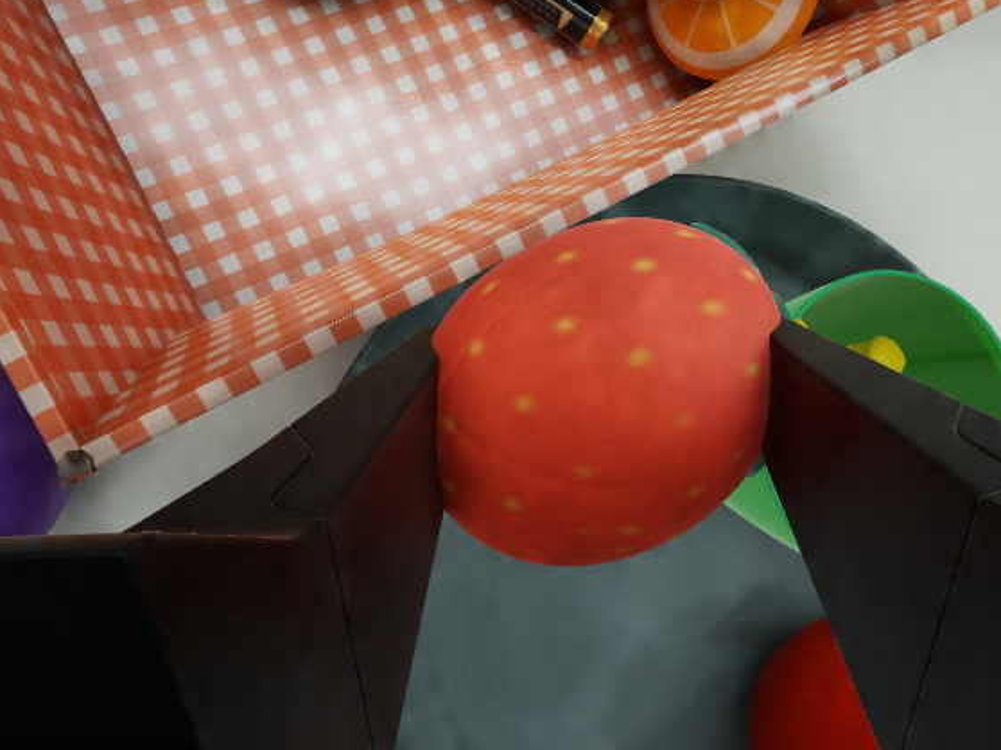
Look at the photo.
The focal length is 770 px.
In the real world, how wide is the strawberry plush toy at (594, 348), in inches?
1.6 inches.
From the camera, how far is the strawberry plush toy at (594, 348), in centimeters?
9.0 centimeters.
